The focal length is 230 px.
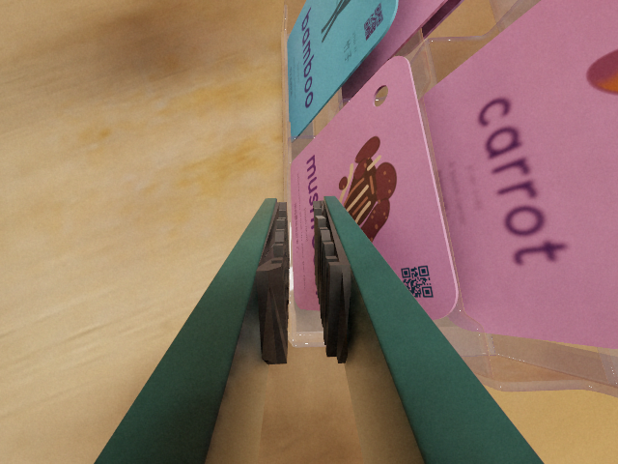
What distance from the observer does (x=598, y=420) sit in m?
0.12

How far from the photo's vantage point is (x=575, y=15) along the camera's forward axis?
5.5 centimetres

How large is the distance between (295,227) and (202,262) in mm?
57

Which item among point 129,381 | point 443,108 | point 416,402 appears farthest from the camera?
point 129,381

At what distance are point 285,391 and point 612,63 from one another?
150mm

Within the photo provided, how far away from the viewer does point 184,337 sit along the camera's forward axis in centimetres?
2.6

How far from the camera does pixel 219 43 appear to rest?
168 mm

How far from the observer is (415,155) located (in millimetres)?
66

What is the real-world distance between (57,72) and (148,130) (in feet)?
0.28

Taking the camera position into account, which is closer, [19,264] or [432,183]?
[432,183]

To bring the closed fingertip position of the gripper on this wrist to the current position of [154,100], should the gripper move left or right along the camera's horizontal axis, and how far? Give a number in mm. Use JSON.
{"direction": "left", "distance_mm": 103}

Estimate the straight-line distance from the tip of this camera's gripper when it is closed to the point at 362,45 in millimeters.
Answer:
74

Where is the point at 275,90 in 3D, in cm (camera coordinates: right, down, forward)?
(-2.3, -9.7, 15.9)

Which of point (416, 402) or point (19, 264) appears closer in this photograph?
point (416, 402)

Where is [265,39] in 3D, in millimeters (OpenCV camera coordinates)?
(-33, -141, 170)

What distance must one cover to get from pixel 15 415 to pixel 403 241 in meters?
0.20

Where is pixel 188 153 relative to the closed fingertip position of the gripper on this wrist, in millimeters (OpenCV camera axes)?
(-74, -50, 62)

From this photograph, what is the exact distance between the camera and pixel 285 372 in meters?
0.12

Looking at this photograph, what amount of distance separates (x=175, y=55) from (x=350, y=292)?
0.21m

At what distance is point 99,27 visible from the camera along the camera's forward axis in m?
0.17

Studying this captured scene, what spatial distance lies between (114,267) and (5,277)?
61mm

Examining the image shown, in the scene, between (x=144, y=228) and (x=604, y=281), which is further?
(x=144, y=228)

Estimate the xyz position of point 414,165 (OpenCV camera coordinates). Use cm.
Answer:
(2.9, -1.8, 6.6)

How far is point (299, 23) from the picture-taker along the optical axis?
141 mm

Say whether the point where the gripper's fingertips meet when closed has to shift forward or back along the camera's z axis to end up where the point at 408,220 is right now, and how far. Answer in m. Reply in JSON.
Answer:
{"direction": "back", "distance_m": 0.017}

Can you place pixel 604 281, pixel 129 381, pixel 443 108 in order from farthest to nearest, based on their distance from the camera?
pixel 129 381 → pixel 443 108 → pixel 604 281

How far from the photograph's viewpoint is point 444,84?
0.08m
